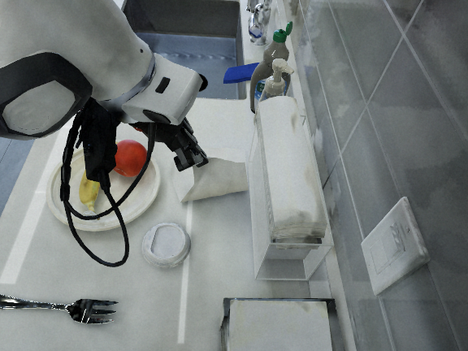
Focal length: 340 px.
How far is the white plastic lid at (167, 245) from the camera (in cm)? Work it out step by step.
Actual size: about 9.0 cm
Endpoints: (142, 245), (190, 245)
Size in pixels = 190 - 142 = 48 px
Distance from the camera = focal length * actual size / size in pixels = 340 * 9.0 / 48 = 63.8 cm
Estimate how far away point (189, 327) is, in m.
0.56
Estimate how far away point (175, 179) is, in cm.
72.9
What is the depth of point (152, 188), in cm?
69.6
